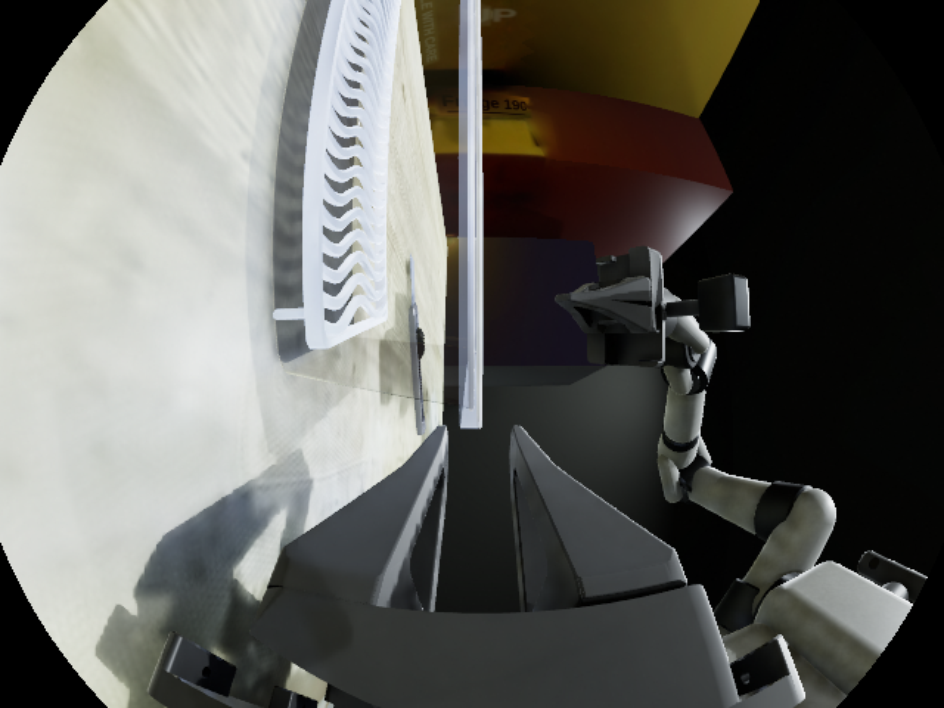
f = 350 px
### Checking alignment with the point at (632,288): does the arm go left or right?
right

### The point at (705,291) is on the left or the right of the end effector?
right

### Work out how much the end effector should move sideways and vertically to point at the translucent plastic lid near (474,22). Give it in millimeters. Leave out the unit. Positive means right and up.
-2, 135

### Looking at this frame, how far are the fingertips from the point at (707,344)? Give it in millimeters. Leave out the unit.
315

### How far is it, along the gripper's heading, from the fingertips to the translucent plastic lid near (474,22)? Give it in millimeters. Leave out the unit.
16

### How far is the point at (705,291) in front of your fingers, counting only the gripper's forward direction? Give it in millimeters. Leave out the unit.
137

### Estimate how much forward motion is left before the fingertips draw level with the point at (632,288). Give it in millimeters. Leave out the unit.
149

